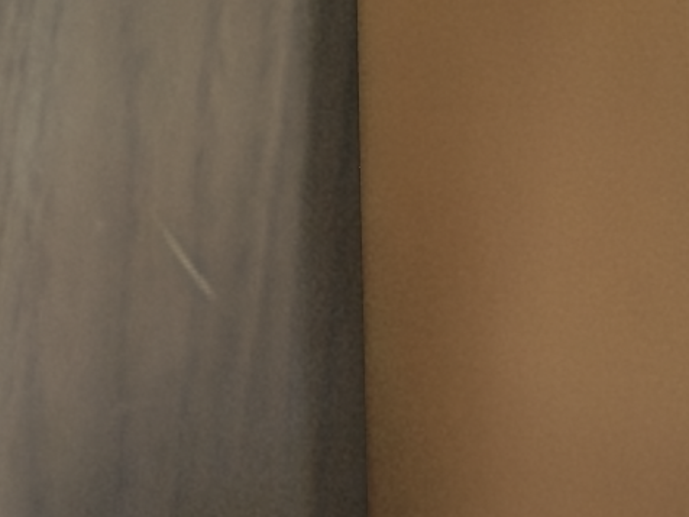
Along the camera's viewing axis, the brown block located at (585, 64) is 5.7 inches out.
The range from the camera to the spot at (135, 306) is 7.9 inches.
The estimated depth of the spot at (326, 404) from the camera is 7.7 inches.
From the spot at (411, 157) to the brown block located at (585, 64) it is 0.9 inches.
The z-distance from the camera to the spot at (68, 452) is 7.8 inches.
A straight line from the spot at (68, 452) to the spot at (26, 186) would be 1.7 inches long.
